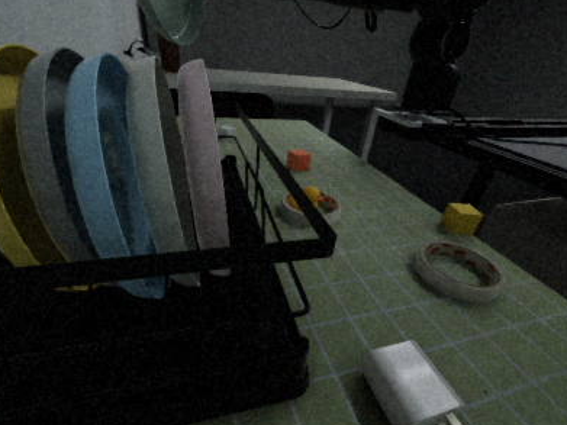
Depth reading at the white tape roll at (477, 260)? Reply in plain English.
About 34.3 centimetres from the camera.
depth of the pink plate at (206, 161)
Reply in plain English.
17.3 centimetres or so.
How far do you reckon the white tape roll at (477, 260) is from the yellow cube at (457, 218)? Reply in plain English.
Approximately 8.1 centimetres.
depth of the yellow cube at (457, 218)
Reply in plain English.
40.6 centimetres or so.
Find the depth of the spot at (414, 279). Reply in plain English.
31.8 centimetres or so.
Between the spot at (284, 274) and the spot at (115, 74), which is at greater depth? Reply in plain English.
Looks like the spot at (284, 274).
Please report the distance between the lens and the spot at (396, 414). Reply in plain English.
16.9 centimetres, roughly.
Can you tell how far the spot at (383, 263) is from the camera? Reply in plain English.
I'd say 33.9 centimetres.
